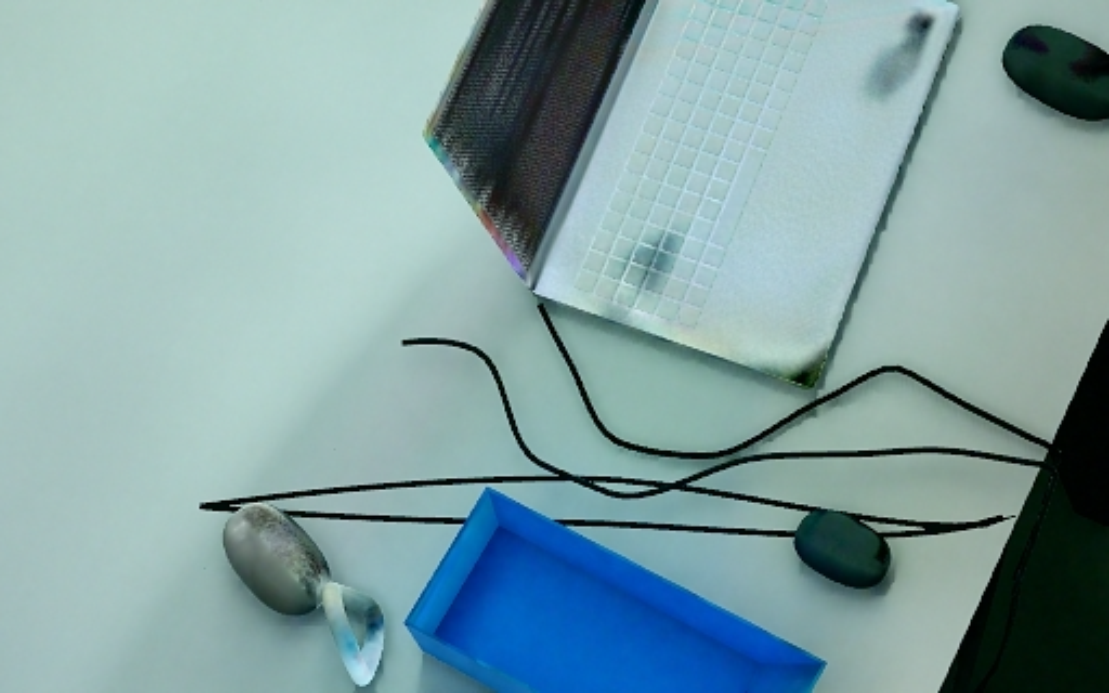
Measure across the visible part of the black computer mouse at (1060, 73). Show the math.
Physical size ≈ 6.2 cm
Edges: (1046, 103), (1079, 37)
Size in the image = √((1079 − 1046)² + (103 − 37)²) = 74 px
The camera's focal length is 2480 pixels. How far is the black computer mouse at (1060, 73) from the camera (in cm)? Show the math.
Distance from the camera = focal length × physical size / size in the image = 2480 × 6.2 / 74 = 207.8 cm
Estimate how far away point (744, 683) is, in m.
1.88
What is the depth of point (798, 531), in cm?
189.8
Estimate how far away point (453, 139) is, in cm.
181.0
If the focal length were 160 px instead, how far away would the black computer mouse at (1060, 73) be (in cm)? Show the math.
Distance from the camera = focal length × physical size / size in the image = 160 × 6.2 / 74 = 13.4 cm
